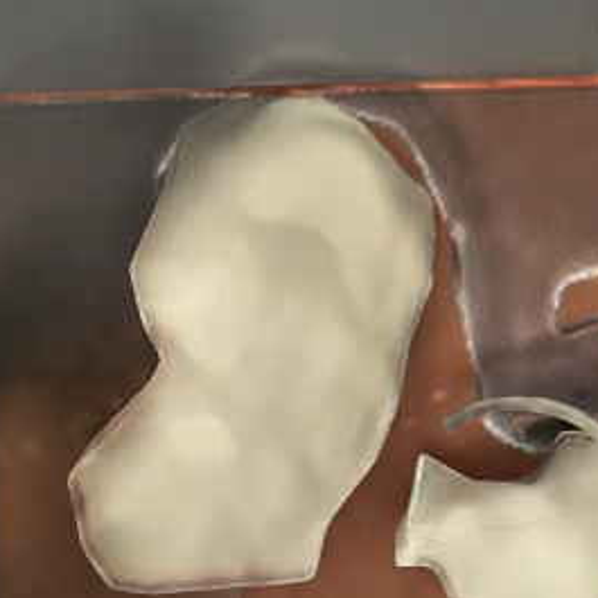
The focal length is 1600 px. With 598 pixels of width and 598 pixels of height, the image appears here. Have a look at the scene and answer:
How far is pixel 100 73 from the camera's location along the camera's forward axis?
22.7cm

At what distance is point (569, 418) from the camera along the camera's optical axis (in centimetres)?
22.7

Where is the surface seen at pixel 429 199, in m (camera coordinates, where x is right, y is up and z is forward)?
(0.018, 0.014, 0.225)

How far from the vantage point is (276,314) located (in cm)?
22.0

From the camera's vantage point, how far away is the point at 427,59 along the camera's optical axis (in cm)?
22.8

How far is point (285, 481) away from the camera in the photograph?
0.713 feet

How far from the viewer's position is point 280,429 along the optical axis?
0.712 ft

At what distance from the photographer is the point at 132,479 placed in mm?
211

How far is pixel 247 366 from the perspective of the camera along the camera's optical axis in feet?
0.71

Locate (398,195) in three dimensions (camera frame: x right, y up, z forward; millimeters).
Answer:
(14, 14, 222)

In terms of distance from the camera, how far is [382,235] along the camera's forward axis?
0.22 metres
